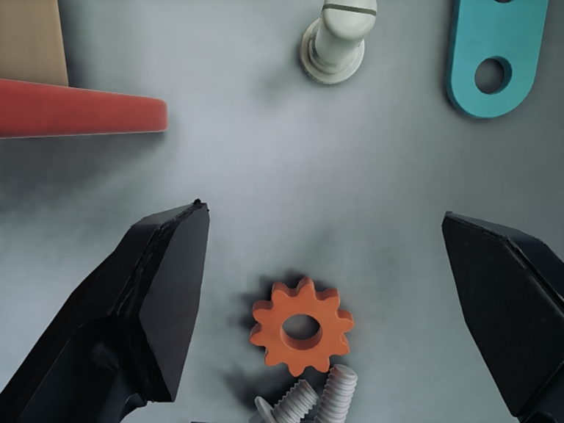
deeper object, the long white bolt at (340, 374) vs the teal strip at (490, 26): the long white bolt
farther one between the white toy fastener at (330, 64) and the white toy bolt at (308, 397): the white toy bolt
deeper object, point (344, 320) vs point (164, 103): point (344, 320)
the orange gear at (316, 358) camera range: 18 centimetres
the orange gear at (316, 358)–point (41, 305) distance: 15 centimetres
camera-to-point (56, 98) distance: 8 centimetres
